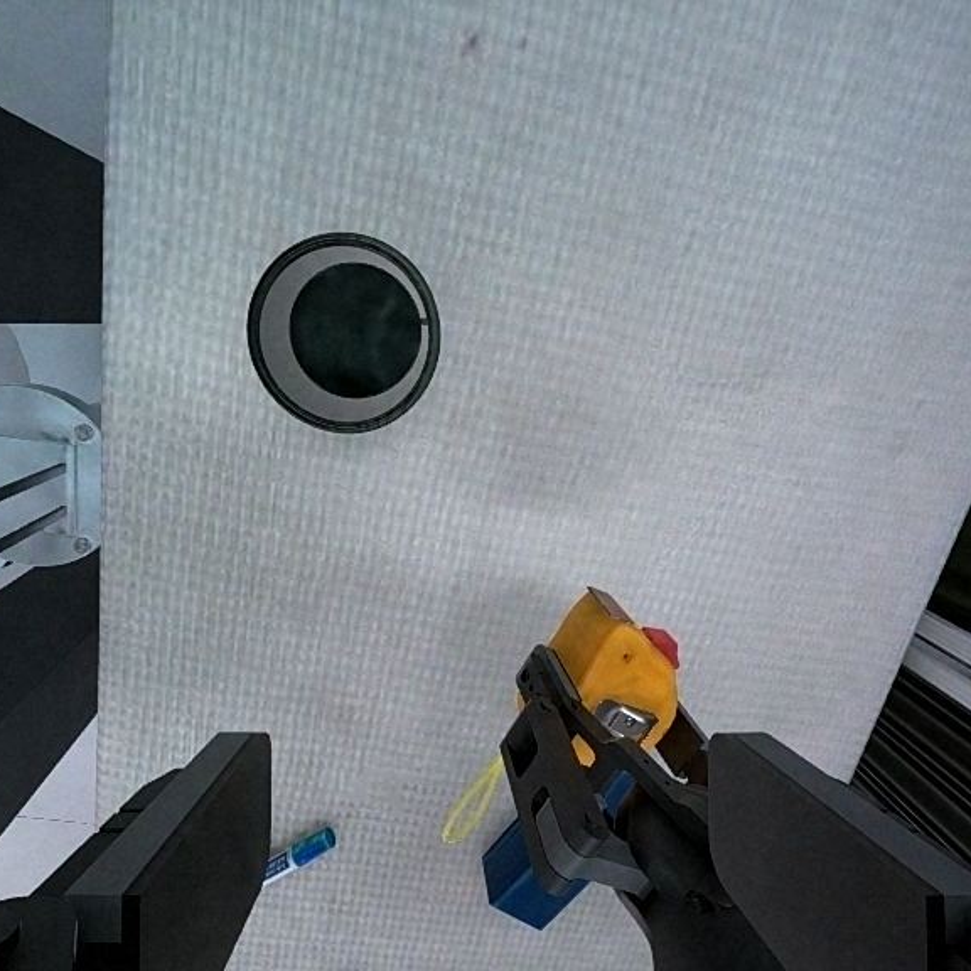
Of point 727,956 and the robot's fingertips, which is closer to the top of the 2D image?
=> the robot's fingertips
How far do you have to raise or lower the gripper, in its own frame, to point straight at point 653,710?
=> down 2.0 inches
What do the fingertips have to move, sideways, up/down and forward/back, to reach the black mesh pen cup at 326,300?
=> left 2.9 inches, up 6.5 inches, forward 9.8 inches
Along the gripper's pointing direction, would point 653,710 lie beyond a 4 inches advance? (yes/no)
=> yes
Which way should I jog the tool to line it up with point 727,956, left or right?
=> right
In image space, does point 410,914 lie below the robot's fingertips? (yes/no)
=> yes
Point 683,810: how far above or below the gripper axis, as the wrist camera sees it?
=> down 2.2 inches
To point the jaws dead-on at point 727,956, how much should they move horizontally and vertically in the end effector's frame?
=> right 2.6 inches, down 2.8 inches
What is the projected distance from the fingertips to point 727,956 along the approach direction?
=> 2.4 inches
